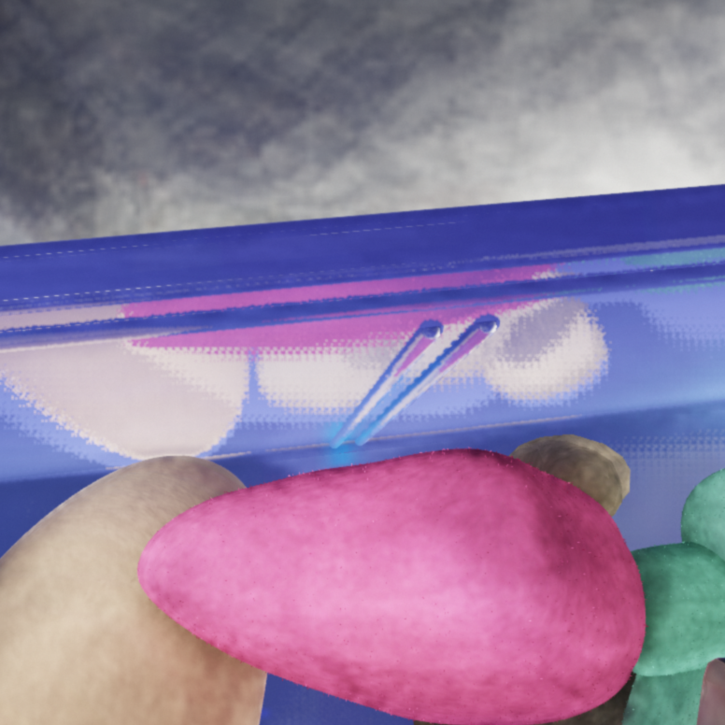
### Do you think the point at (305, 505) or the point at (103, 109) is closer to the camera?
the point at (103, 109)

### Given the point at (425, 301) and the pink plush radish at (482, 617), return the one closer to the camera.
the point at (425, 301)

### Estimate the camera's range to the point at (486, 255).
2.9 inches

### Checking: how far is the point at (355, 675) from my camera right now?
4.5 inches

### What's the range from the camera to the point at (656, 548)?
5.5 inches

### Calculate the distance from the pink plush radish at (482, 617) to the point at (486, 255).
2.0 inches

